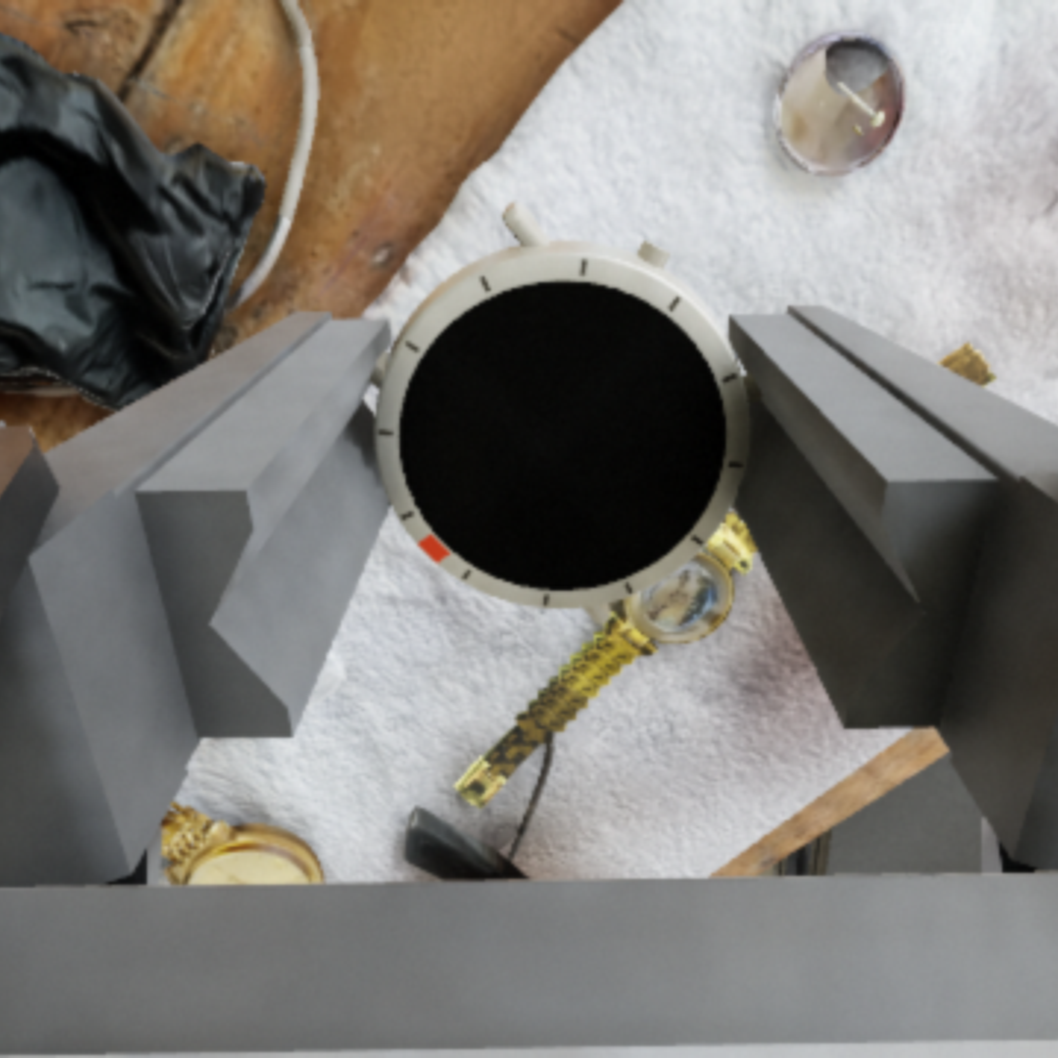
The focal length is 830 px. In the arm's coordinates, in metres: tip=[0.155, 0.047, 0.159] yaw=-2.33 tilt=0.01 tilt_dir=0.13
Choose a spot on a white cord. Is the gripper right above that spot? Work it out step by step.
White cord: at (292, 174)
Spot straight below the gripper: (558, 288)
Offset right in the picture ≈ -0.059 m
Offset up in the picture ≈ 0.024 m
Picture right, in the arm's axes = (cos(yaw), sin(yaw)) = (cos(-2.33), sin(-2.33)) = (-0.688, -0.725)
Picture up, in the arm's axes = (-sin(yaw), cos(yaw)) = (0.725, -0.688)
Move = offset right · picture right + offset up · picture up = -0.059 · (-0.688, -0.725) + 0.024 · (0.725, -0.688) = (0.058, 0.026) m
Goal = tip + move = (0.155, 0.047) + (0.058, 0.026) = (0.213, 0.073) m
Distance to move = √(0.058² + 0.026²) = 0.064 m
Lined up (within 0.02 m)? 0.064 ≥ 0.02, so no
